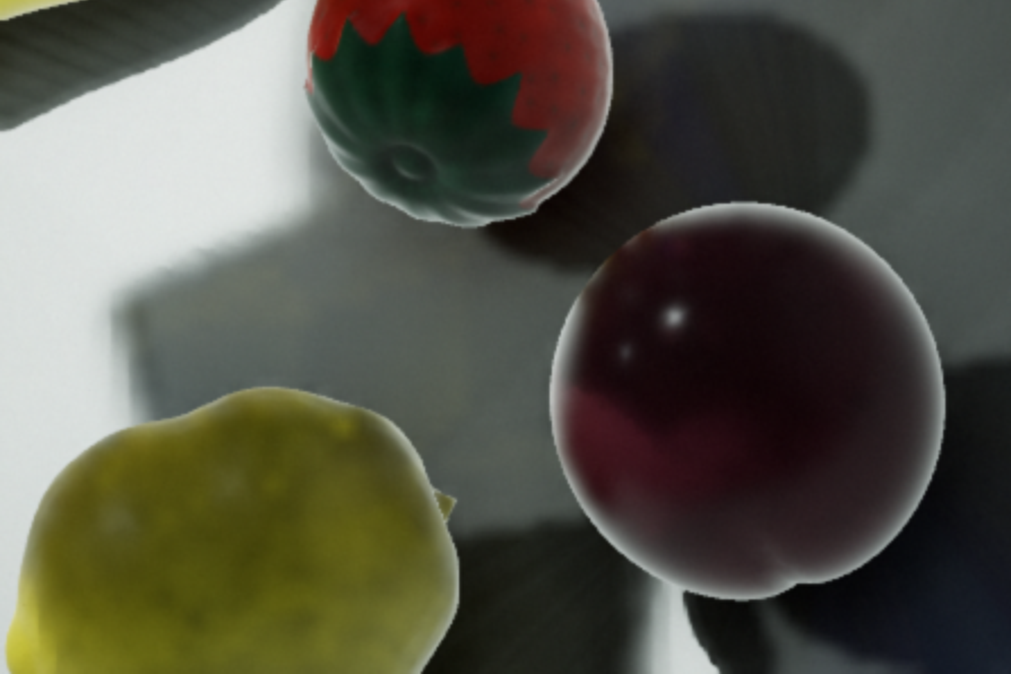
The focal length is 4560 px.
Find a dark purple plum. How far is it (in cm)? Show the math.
Pixel: (718, 419)
Opposite edges: (556, 450), (936, 347)
Size in the image = sqrt((936 - 556)**2 + (450 - 347)**2) = 394 px
Real size ~ 5.0 cm
Depth = focal length * real size / size in the image = 4560 * 5.0 / 394 = 57.9 cm
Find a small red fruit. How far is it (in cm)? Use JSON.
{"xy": [482, 7], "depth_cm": 64.0}
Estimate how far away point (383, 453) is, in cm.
59.8
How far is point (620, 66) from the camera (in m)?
0.679
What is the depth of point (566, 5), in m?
0.647
